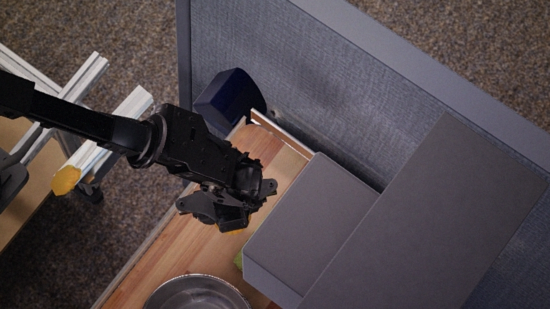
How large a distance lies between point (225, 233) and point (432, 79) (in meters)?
0.290

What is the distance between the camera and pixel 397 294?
0.918 meters

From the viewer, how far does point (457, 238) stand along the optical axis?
0.929 m

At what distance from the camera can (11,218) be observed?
72.28 inches

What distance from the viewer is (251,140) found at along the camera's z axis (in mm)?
1497

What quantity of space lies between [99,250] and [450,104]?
872 mm

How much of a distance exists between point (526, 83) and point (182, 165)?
0.977 metres

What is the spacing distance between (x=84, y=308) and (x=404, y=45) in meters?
0.867

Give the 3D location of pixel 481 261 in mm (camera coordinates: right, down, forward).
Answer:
(136, 71, 925)

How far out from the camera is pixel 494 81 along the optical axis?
6.823 ft

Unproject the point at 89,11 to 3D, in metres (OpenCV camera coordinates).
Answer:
(-0.278, -0.215, 2.102)

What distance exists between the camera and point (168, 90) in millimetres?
2069

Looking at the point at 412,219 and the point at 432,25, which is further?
the point at 432,25

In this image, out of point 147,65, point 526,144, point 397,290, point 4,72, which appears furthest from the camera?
point 147,65

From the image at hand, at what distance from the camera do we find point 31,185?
184.9cm

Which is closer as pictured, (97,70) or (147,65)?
(97,70)

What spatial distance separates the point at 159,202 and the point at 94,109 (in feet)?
0.563

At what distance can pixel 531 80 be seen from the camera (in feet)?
6.827

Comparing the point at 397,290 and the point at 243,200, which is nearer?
the point at 397,290

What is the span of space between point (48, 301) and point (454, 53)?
2.287 ft

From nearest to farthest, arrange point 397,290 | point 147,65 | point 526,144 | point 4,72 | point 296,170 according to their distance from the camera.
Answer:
point 397,290, point 4,72, point 526,144, point 296,170, point 147,65

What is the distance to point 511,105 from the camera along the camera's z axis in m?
2.069

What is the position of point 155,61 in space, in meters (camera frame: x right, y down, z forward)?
(-0.177, -0.138, 2.081)
